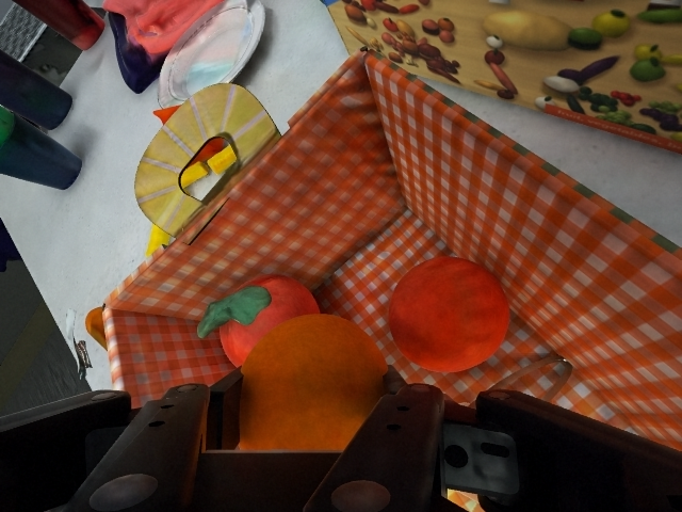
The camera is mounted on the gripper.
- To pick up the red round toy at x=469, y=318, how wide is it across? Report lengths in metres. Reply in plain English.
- About 0.052 m.
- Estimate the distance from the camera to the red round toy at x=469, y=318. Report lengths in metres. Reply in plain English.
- 0.133 m.
